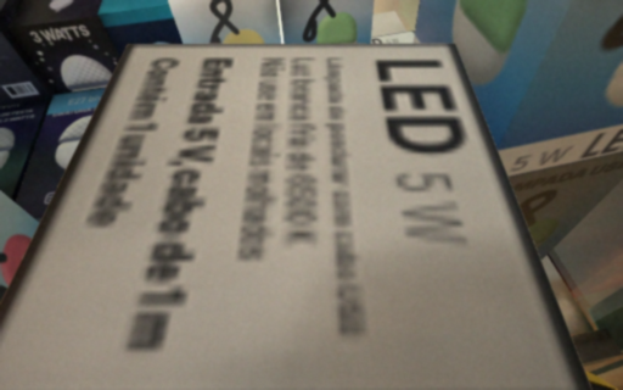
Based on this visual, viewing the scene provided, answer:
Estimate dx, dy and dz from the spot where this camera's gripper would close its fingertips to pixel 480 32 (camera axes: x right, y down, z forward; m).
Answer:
(0.047, -0.076, 0.003)

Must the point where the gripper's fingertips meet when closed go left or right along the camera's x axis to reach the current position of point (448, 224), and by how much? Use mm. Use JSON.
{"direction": "right", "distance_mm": 20}

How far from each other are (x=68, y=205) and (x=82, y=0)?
1.118 ft

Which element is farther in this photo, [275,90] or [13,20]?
[13,20]

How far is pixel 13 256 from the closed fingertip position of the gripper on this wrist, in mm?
132

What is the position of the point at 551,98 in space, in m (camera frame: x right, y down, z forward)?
(0.056, -0.023, 0.089)

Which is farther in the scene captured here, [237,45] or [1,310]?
[237,45]

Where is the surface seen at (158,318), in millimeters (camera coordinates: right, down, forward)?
(-16, 13, 40)

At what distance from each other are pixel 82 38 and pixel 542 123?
336 millimetres

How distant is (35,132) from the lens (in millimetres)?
310

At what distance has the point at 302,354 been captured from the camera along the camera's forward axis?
38 mm

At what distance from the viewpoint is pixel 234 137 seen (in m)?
0.055

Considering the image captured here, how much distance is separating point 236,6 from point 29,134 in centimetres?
21.4

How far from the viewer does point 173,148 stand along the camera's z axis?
0.054 m

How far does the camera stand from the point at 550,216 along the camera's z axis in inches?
5.67

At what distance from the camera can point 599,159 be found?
11.7 centimetres

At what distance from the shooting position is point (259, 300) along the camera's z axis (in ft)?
0.134

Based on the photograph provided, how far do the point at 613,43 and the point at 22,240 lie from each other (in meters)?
0.209

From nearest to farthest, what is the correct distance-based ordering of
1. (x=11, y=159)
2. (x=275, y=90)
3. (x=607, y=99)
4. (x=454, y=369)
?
(x=454, y=369)
(x=275, y=90)
(x=607, y=99)
(x=11, y=159)

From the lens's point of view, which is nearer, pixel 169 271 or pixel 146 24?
pixel 169 271

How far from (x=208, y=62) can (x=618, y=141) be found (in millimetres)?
118

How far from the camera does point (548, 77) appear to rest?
0.083 meters

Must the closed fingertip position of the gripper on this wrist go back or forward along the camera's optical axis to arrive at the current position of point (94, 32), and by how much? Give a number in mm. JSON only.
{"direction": "forward", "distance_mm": 207}

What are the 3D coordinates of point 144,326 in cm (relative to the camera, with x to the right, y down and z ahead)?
(-1.7, 1.4, 3.9)

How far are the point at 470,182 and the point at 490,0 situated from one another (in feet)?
0.209

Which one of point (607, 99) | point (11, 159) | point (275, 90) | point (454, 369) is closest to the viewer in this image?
point (454, 369)

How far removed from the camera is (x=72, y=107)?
1.066ft
